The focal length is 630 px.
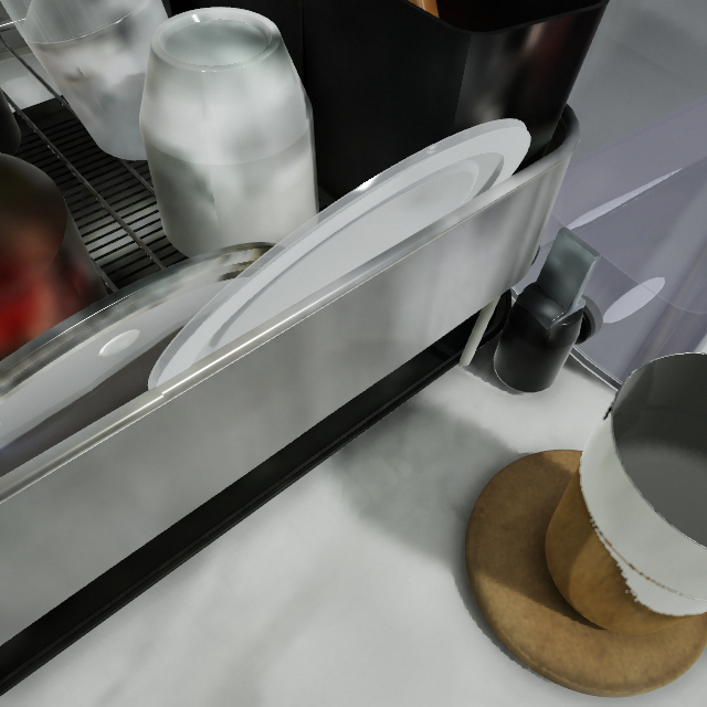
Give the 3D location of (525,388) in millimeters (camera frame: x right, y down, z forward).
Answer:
(84, 17, 308)

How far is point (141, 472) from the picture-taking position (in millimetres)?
169

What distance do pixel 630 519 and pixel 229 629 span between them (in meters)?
0.157

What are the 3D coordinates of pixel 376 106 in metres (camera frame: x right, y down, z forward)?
(0.008, -0.092, 0.234)

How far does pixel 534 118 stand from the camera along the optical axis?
0.736ft

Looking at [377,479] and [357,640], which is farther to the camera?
[377,479]

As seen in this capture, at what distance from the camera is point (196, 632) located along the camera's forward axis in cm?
24.5

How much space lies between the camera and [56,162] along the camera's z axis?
406mm

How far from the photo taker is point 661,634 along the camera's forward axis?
239mm

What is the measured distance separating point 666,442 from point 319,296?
145mm

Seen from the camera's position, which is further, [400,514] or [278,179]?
[400,514]

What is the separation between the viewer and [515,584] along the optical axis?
24.8 centimetres

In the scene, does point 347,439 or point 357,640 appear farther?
point 347,439

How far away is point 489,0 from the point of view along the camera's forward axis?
239mm

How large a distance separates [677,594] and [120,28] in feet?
0.969

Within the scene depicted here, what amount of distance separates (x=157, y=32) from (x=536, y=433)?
234 millimetres

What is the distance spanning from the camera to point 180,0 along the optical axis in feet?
1.038
